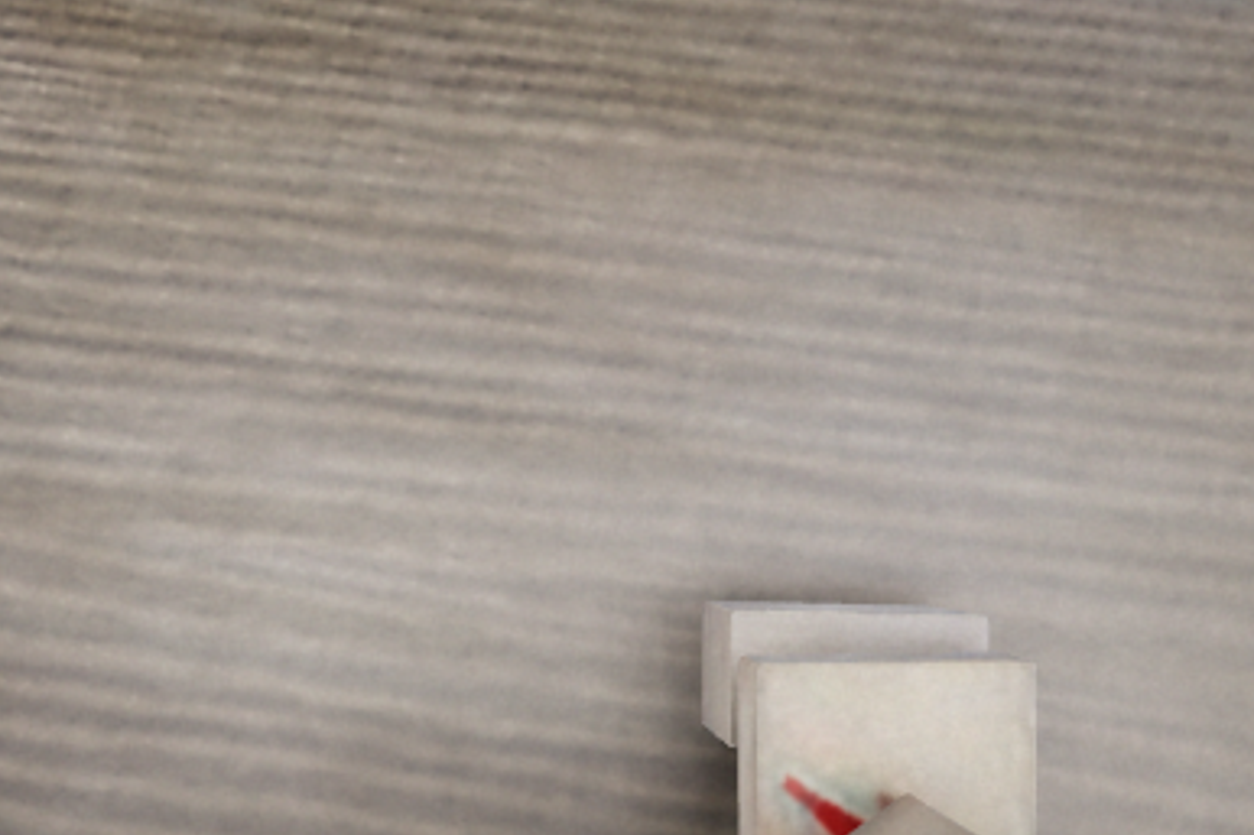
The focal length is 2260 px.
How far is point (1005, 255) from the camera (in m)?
0.28
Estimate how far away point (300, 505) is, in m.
0.28
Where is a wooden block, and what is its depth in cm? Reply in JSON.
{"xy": [719, 631], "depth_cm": 26.0}
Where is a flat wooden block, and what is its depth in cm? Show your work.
Position in the image: (791, 771)
Opposite edges: (737, 781), (1036, 777)
Size in pixels = √((1036 - 737)² + (781 - 777)²) = 299 px
Real size ≈ 3.1 cm
Depth = focal length · real size / size in pixels = 2260 · 3.1 / 299 = 23.4 cm
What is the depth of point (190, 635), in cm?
27.9
